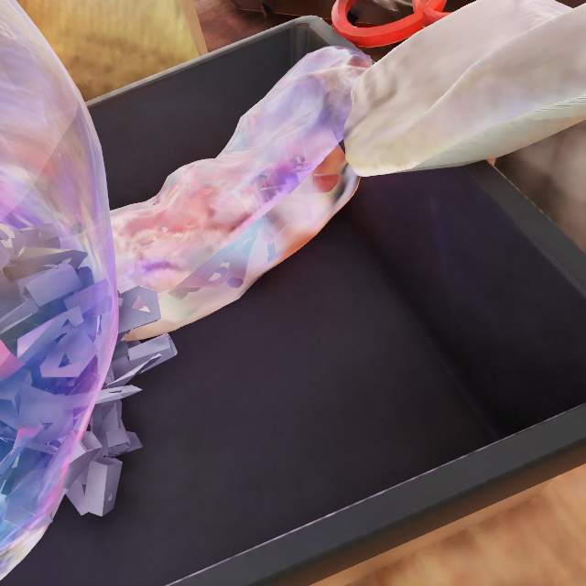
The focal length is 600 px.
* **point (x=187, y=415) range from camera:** 21 cm
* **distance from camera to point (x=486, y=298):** 17 cm
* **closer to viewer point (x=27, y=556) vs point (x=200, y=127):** Point (x=27, y=556)
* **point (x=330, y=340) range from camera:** 22 cm
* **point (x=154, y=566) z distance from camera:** 17 cm
